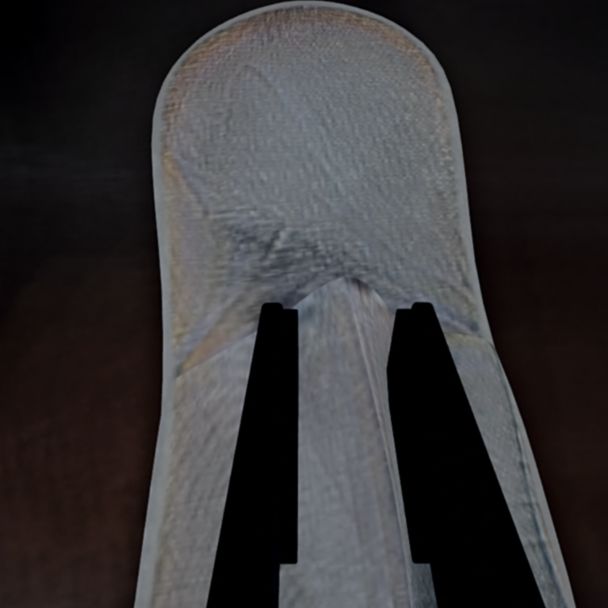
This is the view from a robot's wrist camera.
Quick one: depth of the spot at (47, 71) in meters?
Answer: 0.232
Distance from the spot at (47, 71) to the spot at (599, 214) in meters?
Answer: 0.240
i need the depth for the spot at (150, 324)
Use meters.
Answer: 0.179
The spot at (504, 420) to the spot at (310, 102), how far in meters?
Answer: 0.137
